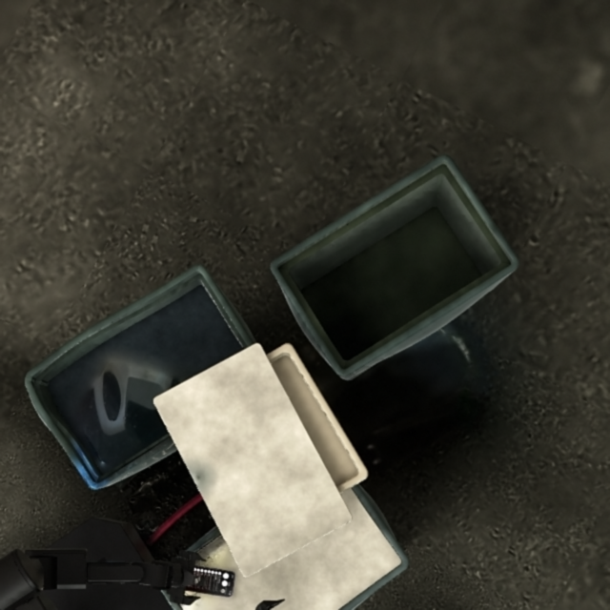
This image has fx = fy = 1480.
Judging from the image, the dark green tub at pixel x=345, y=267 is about 0.64 m long.
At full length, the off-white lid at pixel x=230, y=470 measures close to 0.56 m.
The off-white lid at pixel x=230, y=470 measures 0.34 m across.
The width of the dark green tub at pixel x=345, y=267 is 0.43 m.
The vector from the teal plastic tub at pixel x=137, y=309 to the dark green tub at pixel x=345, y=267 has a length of 0.73 m.
